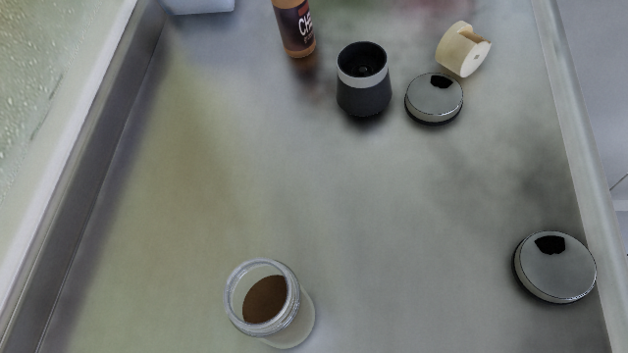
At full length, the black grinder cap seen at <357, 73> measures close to 8 cm.
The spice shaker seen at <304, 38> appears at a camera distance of 46 cm.
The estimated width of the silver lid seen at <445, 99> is 6 cm.
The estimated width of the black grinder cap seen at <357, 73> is 5 cm.
